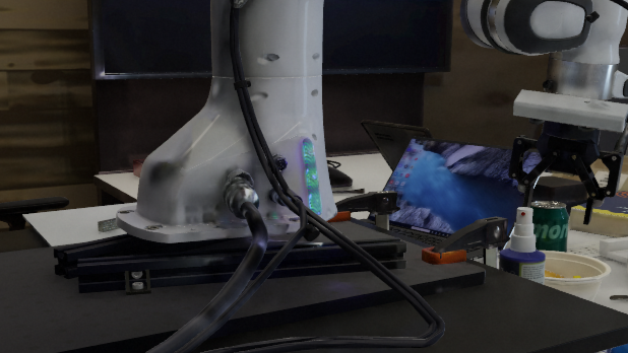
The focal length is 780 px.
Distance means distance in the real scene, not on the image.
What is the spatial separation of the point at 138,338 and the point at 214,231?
145 millimetres

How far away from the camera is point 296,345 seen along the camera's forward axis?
1.701ft

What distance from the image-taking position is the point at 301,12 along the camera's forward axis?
72.9cm

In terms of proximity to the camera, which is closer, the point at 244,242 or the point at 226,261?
the point at 226,261

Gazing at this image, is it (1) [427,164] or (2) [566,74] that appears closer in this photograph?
(2) [566,74]

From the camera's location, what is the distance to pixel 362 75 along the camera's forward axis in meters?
2.709

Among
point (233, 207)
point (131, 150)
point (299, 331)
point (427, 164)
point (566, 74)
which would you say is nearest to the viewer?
point (299, 331)

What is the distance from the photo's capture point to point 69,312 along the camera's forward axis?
62.5 centimetres

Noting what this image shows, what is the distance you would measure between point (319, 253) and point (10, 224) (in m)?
1.579

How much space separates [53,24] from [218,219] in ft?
6.619

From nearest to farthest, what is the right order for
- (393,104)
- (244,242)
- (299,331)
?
(299,331), (244,242), (393,104)

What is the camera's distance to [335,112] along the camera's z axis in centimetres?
267.9

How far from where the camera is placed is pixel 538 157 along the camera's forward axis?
147.2 centimetres

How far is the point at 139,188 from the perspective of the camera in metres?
0.754

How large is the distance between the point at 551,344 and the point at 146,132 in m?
1.920

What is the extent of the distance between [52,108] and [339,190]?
1.079m

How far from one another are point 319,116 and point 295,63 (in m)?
0.064

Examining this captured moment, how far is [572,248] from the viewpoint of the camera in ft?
4.795

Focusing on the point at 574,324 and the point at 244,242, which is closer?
the point at 574,324

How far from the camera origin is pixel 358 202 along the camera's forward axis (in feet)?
3.190

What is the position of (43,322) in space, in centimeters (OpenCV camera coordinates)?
(-21.2, 11.4, 60.4)

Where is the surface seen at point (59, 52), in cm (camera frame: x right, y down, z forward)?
(-83.0, -40.6, 253.2)

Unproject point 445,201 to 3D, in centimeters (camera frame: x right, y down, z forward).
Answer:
(26.0, 4.9, 155.0)
